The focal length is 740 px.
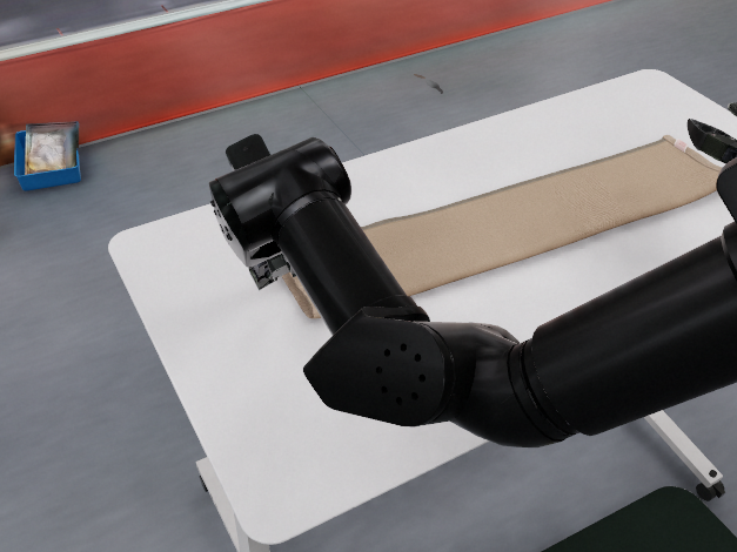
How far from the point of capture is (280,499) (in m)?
0.85

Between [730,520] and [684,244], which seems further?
[730,520]

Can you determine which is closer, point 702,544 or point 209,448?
point 209,448

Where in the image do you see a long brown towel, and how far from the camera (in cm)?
(557, 221), 122.1 cm

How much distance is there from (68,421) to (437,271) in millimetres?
1193

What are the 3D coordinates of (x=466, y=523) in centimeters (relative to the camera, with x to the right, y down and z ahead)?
(22.1, 56.5, 169.3)

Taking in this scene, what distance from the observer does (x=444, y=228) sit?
1.20 meters

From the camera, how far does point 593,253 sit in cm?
118.7

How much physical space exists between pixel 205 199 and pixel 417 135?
2.806 ft

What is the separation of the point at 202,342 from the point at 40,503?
0.96m

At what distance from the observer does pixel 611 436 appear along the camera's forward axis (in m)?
1.88

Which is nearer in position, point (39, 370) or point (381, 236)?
point (381, 236)

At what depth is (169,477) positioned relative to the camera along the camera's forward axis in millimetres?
1738

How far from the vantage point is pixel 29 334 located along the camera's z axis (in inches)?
80.42

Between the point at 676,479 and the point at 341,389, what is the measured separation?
1496mm

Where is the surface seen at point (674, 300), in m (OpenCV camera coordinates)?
(0.182, 0.015, 0.454)

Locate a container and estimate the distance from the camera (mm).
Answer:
(72, 147), 2572 mm

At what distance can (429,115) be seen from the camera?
115.66 inches

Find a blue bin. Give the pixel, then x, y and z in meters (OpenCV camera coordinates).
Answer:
[37, 182], at (-1.145, -0.323, 2.493)

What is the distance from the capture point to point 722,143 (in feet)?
3.30
